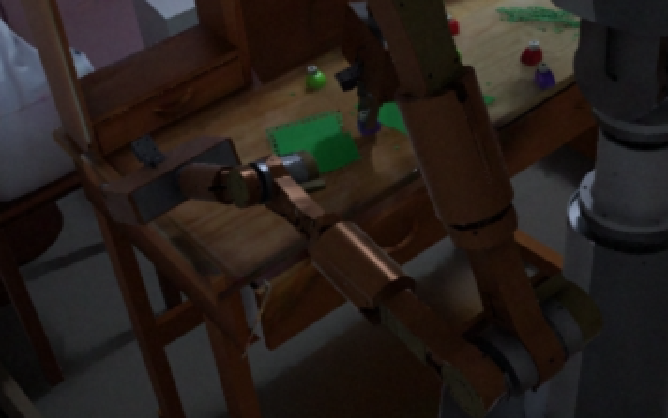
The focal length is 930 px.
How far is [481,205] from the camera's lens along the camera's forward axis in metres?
0.748

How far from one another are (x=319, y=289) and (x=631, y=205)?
1.363 feet

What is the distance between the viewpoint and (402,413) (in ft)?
6.443

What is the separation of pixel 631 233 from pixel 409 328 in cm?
45.5

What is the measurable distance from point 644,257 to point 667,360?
0.739ft

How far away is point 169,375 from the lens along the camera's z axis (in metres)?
1.841

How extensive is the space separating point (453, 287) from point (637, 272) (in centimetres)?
103.9

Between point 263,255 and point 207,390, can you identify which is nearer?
point 263,255

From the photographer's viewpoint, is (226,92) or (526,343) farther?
(226,92)

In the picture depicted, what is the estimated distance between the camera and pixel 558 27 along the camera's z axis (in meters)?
1.589

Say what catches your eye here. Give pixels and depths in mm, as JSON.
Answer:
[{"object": "green sheet", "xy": [291, 139], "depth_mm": 1403}]

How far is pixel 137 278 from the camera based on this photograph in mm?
1666

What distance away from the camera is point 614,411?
1372 millimetres

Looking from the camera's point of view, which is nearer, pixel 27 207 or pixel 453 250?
pixel 27 207

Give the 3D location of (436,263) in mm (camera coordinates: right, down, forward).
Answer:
(250, 133, 2301)

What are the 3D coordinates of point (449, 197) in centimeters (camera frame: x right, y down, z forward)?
(9.2, -0.9, 75.0)

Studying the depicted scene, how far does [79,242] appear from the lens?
249.2cm

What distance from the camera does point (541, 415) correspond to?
4.952 feet
